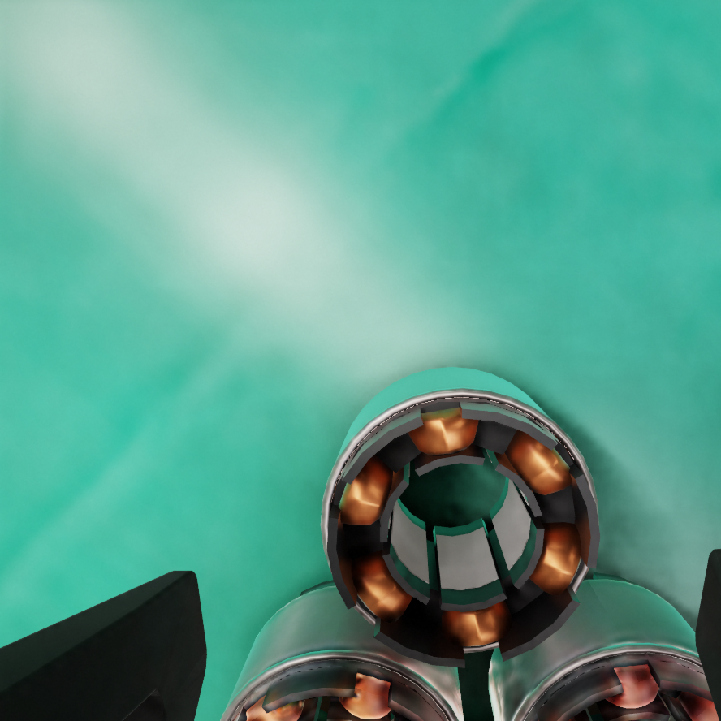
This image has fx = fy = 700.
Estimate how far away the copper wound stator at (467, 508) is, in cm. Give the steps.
Actual span ≈ 4.5 cm
Endpoints: (404, 656), (519, 389)
Apparent span = √((519 − 404)² + (656 − 389)²) = 291 px
Distance from the camera = focal length × actual span ÷ apparent span = 700 × 4.5 ÷ 291 = 10.8 cm
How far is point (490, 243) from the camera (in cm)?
13.8
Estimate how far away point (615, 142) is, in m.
0.134
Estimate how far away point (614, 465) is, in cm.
14.6
